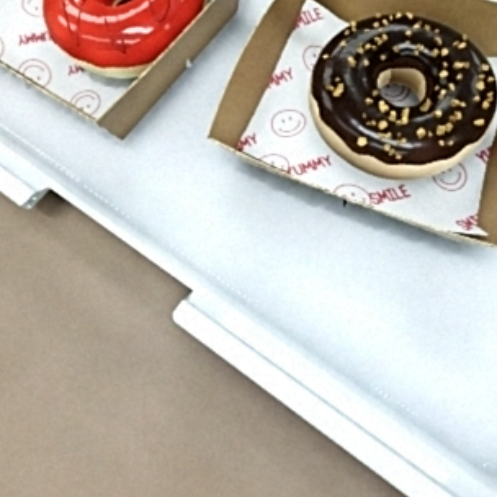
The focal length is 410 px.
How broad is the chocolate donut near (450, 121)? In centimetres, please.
9.1 centimeters
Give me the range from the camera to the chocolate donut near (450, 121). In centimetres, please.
18.8 centimeters
